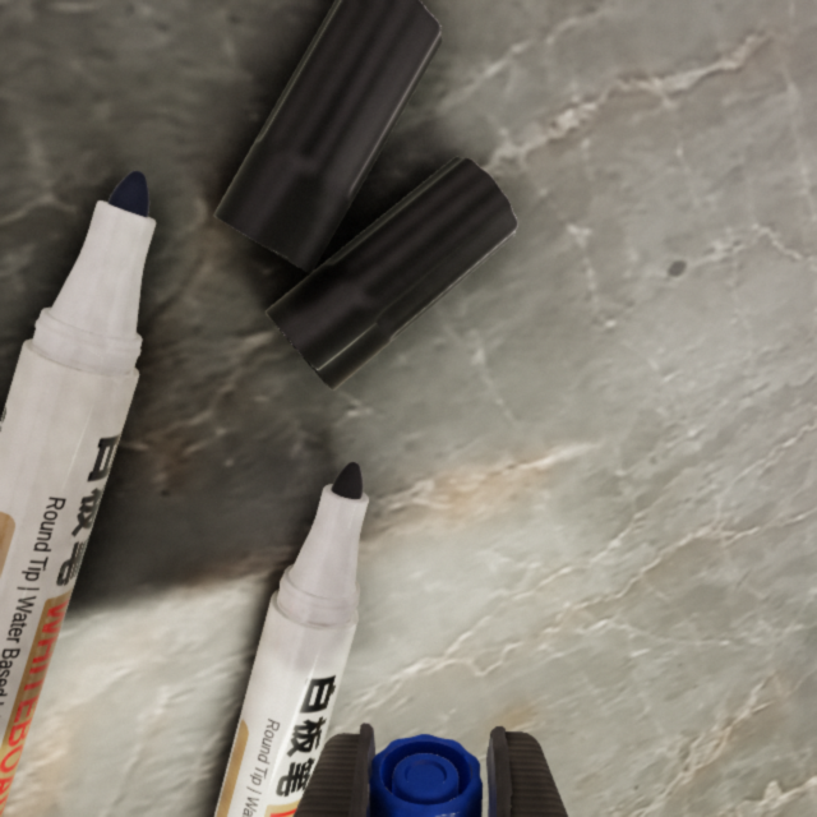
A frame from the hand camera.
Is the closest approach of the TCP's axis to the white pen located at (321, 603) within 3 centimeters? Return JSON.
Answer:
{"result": true}
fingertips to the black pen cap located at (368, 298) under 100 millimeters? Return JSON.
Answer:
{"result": true}
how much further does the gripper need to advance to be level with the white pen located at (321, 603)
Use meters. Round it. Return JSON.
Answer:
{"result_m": 0.02}
